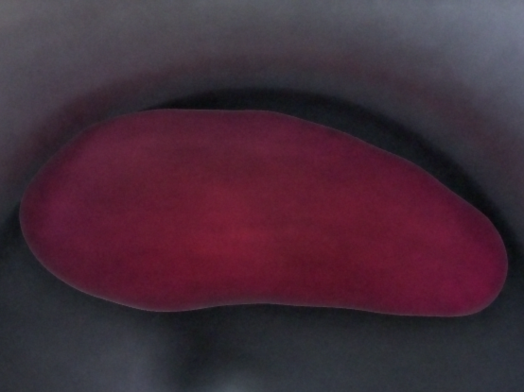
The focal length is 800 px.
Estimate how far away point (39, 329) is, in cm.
20.0
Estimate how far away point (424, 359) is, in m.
0.201
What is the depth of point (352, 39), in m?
0.161
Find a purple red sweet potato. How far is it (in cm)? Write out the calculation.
Pixel: (112, 212)
Endpoints: (19, 207), (484, 215)
Size in the image = sqrt((484 - 19)^2 + (215 - 207)^2) = 465 px
Real size ≈ 10.1 cm
Distance from the camera = focal length * real size / size in the image = 800 * 10.1 / 465 = 17.4 cm
